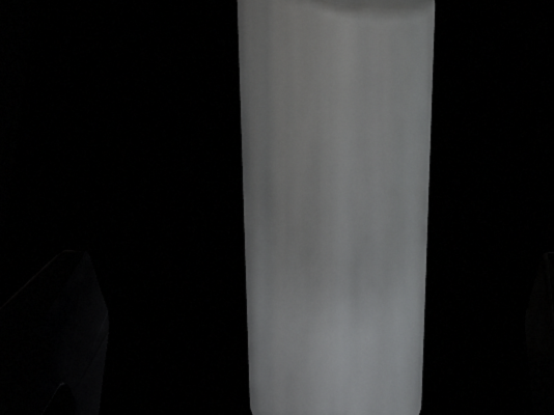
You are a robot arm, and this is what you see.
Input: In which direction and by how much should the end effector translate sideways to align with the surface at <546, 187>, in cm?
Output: 4.6 cm to the right or so.
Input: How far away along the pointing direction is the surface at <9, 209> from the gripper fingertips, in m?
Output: About 0.052 m, forward only.
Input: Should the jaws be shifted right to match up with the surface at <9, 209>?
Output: No
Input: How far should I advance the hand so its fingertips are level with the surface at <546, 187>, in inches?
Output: It's 2.1 in.
